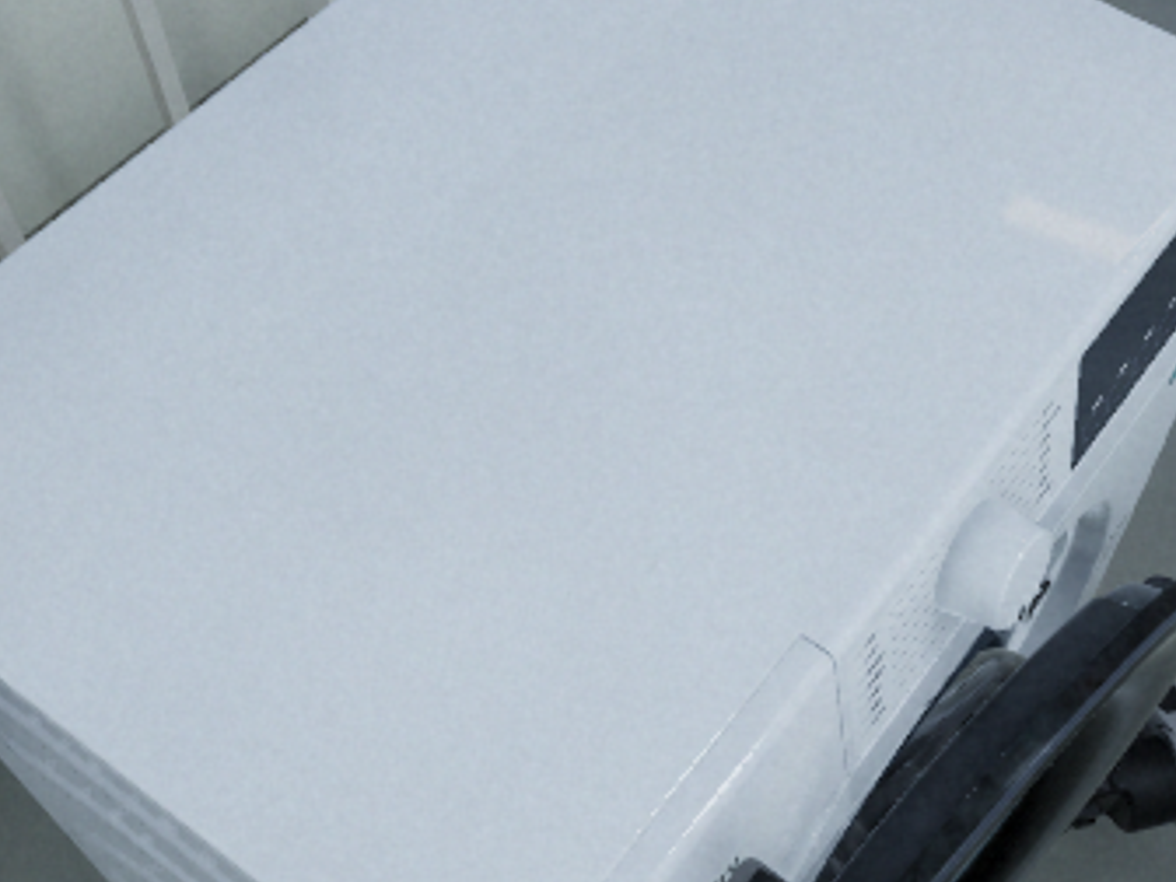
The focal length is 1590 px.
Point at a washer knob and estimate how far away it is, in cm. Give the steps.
Position in the image: (985, 589)
Endpoints: (967, 619), (1019, 515)
Size in pixels = √((1019 - 967)² + (619 - 515)²) = 116 px
Real size ≈ 4.9 cm
Distance from the camera = focal length × real size / size in pixels = 1590 × 4.9 / 116 = 67.2 cm
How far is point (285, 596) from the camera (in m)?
0.622
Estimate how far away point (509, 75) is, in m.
0.772
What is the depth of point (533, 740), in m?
0.594
